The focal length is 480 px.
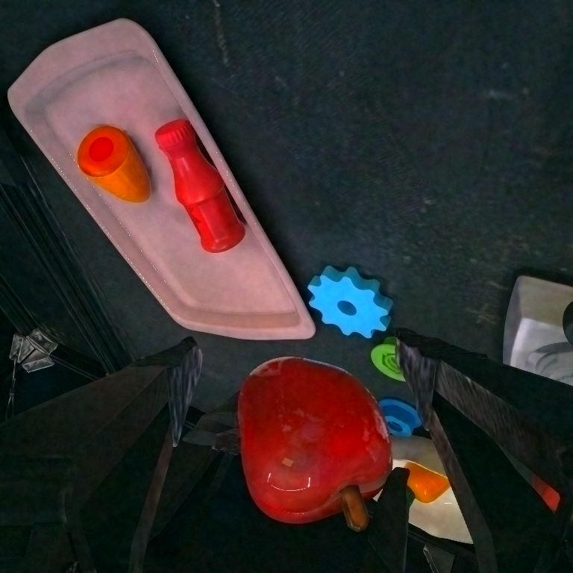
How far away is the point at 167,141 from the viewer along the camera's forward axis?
242 mm

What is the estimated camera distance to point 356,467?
147 millimetres

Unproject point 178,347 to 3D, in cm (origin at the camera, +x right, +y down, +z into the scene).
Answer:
(-3.1, 1.7, 13.8)

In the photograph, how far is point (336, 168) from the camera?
0.236 metres

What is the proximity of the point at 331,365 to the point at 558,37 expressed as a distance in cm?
13.2

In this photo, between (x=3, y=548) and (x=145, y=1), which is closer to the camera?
(x=3, y=548)

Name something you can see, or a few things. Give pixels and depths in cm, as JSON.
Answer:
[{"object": "red toy apple", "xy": [297, 415], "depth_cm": 14.9}, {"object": "light blue gear", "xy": [335, 300], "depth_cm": 29.2}, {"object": "red cylindrical toy", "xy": [218, 215], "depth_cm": 26.9}]

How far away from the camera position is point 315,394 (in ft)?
0.503

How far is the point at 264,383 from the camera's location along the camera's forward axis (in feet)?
0.530

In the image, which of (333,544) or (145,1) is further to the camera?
(333,544)

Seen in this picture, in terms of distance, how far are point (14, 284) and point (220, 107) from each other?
0.469 m

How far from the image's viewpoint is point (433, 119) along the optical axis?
0.196 metres

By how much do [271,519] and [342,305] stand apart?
32.2cm

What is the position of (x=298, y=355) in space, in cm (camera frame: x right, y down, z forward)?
(1.0, 5.4, 37.9)

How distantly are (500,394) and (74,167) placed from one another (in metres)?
0.325

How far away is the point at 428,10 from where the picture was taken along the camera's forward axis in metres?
0.170

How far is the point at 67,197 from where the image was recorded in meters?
0.381
